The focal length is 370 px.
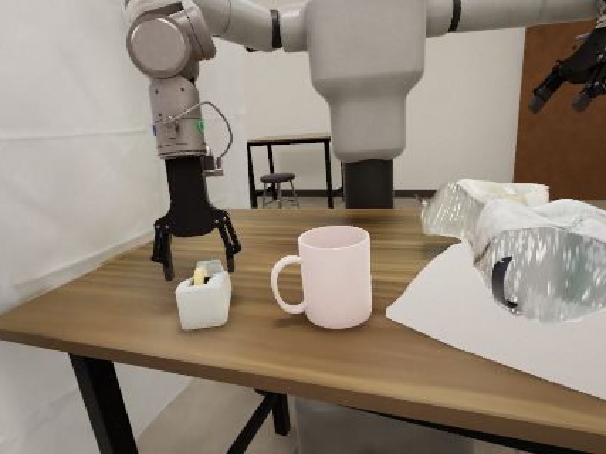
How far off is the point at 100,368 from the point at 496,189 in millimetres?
657

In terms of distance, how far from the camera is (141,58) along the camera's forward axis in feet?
1.311

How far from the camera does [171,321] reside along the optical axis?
462mm

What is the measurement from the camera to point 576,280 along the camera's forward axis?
1.147ft

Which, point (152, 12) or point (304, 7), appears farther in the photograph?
point (304, 7)

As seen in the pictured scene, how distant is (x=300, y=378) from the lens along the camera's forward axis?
0.344m

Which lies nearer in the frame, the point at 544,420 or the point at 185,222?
the point at 544,420

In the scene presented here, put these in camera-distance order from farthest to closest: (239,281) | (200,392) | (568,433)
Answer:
(200,392) → (239,281) → (568,433)

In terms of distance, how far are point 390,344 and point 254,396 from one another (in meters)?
1.132

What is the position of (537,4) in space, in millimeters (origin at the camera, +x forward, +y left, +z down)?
(784, -494, -468)

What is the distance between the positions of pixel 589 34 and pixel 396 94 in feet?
1.186

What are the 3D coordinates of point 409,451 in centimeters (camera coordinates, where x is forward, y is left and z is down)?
(95.7, -27.4, 58.1)

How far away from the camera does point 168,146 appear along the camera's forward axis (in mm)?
422

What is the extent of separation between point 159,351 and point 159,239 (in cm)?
13.3

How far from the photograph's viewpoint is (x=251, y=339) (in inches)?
16.11

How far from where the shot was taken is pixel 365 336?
1.301 feet

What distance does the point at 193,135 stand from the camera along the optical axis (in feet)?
1.409
